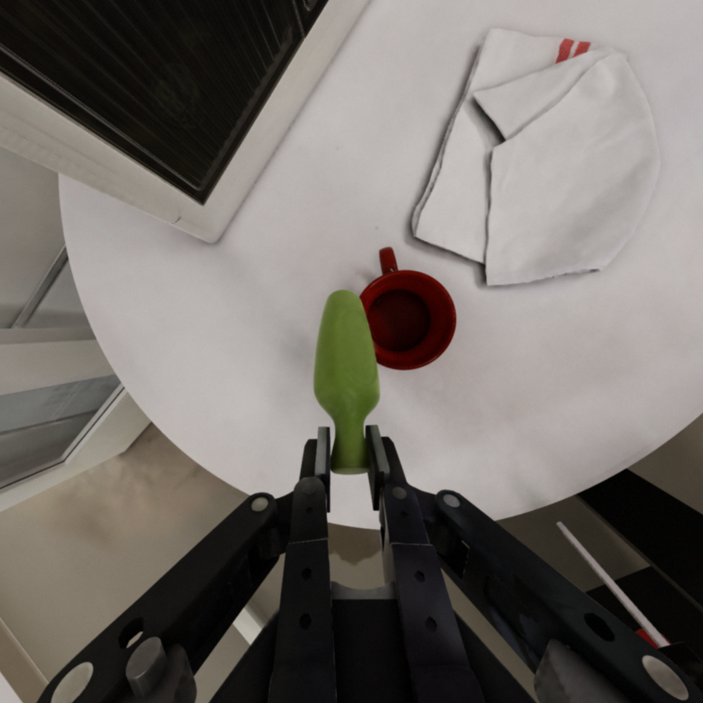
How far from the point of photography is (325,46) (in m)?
0.260

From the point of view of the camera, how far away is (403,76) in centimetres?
27.2

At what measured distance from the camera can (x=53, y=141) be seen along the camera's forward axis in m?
0.149

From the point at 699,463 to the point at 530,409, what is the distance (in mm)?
1252

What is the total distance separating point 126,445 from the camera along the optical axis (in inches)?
48.45

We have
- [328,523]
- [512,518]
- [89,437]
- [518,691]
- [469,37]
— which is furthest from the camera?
[328,523]

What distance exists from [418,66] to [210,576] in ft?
1.460

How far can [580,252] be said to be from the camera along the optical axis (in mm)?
245

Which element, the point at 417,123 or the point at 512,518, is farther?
the point at 512,518

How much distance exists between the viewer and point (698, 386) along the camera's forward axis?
278mm

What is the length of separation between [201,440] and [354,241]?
0.363 metres

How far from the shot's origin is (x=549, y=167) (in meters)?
0.248

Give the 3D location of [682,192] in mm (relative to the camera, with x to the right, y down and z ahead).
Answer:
(326, -160, 258)

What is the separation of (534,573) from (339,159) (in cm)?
37.4

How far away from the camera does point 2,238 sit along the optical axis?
1.423 ft

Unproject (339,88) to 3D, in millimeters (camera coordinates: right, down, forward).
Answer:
(-16, -314, 281)

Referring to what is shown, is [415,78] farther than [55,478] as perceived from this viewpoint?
No
